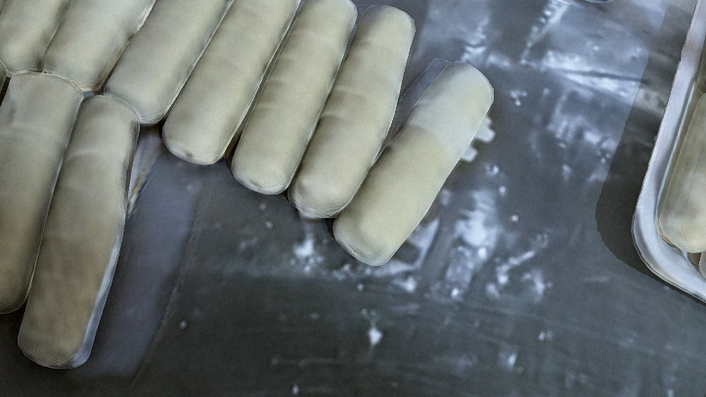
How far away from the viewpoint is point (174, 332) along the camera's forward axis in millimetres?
268

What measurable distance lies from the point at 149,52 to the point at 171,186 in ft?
0.172

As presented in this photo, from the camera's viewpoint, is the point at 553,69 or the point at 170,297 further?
the point at 553,69

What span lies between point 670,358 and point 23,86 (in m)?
0.271

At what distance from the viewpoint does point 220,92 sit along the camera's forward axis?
0.289 meters

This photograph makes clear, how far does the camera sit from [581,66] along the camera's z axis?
0.361m

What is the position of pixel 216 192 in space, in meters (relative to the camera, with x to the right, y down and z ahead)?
(-0.053, -0.002, 0.295)

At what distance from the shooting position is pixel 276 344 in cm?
27.3

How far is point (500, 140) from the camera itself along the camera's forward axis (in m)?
0.333

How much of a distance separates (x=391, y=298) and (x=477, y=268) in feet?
0.129

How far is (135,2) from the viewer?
303 mm

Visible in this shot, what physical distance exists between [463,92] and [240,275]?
119 millimetres

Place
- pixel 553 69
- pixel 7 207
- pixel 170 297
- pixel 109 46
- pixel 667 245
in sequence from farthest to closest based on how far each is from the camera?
pixel 553 69
pixel 667 245
pixel 109 46
pixel 170 297
pixel 7 207

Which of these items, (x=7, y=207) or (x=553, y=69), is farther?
(x=553, y=69)

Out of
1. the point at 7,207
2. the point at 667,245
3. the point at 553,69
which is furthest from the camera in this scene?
the point at 553,69

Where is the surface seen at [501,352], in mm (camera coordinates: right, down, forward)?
(57, 59, 290)

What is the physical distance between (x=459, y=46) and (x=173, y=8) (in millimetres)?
131

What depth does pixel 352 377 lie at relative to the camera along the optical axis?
10.78 inches

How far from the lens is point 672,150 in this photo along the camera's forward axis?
0.324m

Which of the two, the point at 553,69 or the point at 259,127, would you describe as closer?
the point at 259,127

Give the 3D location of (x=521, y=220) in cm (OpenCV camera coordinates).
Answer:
(7.1, 0.9, 31.7)

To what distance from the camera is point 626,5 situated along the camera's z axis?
385mm

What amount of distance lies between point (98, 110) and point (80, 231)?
4.9 cm
